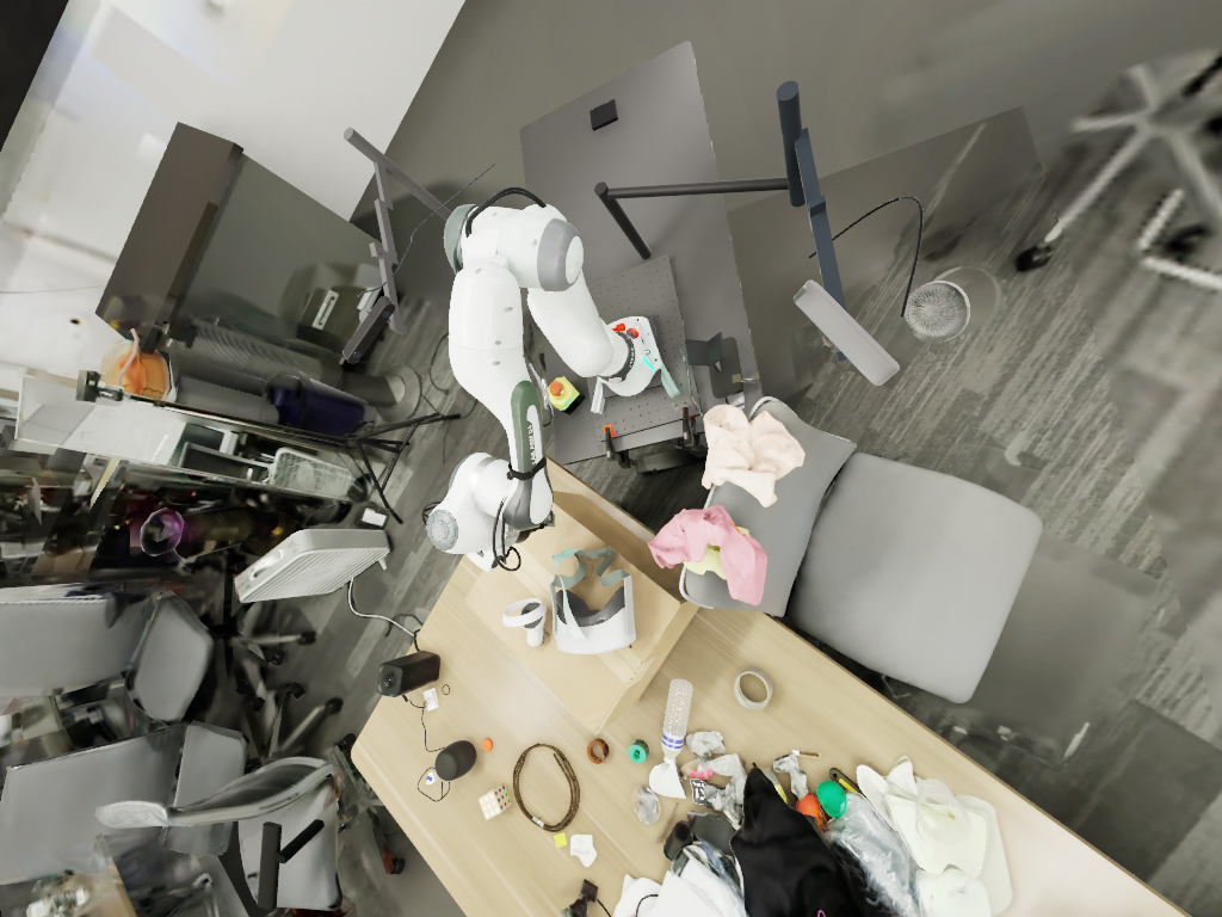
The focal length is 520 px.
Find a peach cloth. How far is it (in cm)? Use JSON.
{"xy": [733, 460], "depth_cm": 95.9}
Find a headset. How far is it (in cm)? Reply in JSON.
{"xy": [619, 631], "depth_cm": 107.1}
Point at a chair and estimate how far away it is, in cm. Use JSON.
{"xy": [301, 802], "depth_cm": 206.9}
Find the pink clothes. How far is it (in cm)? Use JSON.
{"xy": [735, 552], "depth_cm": 96.6}
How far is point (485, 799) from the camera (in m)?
1.461
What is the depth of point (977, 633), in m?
1.244
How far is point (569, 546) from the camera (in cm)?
123.4
